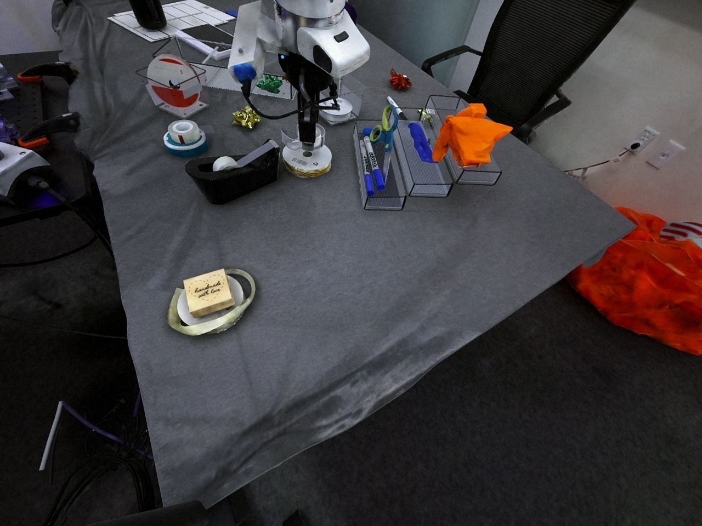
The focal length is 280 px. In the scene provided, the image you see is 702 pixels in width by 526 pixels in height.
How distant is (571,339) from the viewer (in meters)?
1.244

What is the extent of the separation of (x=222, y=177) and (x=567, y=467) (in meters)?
1.365

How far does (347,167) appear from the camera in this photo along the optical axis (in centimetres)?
60.5

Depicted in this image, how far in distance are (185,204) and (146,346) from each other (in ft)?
0.827

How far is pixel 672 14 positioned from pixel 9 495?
2.861 metres

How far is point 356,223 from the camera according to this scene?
20.41 inches

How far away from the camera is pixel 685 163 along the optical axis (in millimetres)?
1304

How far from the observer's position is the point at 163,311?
1.277ft

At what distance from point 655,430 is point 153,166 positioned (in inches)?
71.20

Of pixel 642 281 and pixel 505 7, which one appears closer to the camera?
pixel 642 281

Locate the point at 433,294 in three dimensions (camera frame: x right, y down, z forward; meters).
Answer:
(0.131, 0.050, 0.451)

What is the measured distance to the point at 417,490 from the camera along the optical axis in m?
0.889

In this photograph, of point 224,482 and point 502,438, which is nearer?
point 224,482

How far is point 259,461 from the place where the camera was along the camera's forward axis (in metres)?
0.304

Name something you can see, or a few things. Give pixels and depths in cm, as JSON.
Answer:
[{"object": "tan wooden block", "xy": [210, 298], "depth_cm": 36.0}, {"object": "black tape dispenser", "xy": [222, 189], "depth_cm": 48.0}, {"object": "clear container", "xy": [197, 93], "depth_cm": 62.1}]

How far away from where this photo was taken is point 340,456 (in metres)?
0.916

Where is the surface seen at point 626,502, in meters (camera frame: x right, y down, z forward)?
(0.904, 0.789, 0.932)
